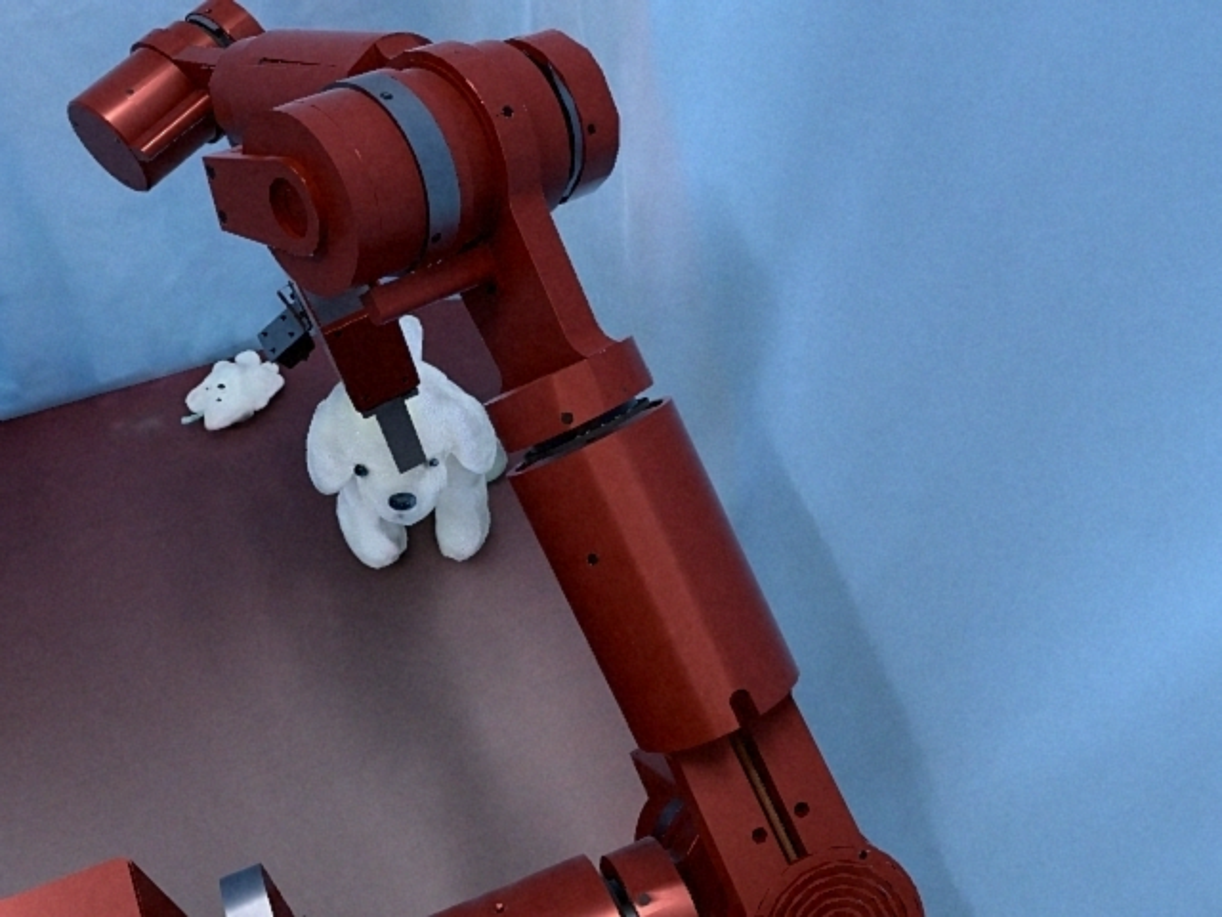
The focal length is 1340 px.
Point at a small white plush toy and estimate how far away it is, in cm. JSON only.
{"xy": [214, 400], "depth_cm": 109.6}
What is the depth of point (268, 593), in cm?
104.5
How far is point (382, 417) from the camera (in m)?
0.86
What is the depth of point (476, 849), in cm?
96.5
